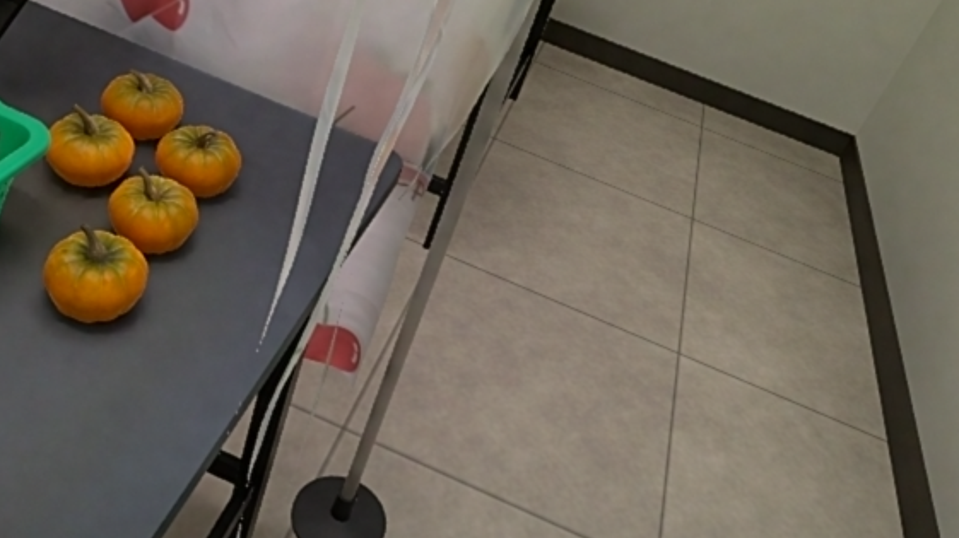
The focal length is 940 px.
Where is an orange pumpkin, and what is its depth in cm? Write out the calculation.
Position in the image: (88, 275)
Opposite edges: (59, 309), (128, 241)
Apparent span = √((128 − 59)² + (309 − 241)²) = 97 px
True span ≈ 7.6 cm
Distance = focal length × true span / apparent span = 940 × 7.6 / 97 = 73.6 cm
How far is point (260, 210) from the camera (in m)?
0.939
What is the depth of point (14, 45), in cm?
106.2
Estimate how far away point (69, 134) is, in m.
0.871
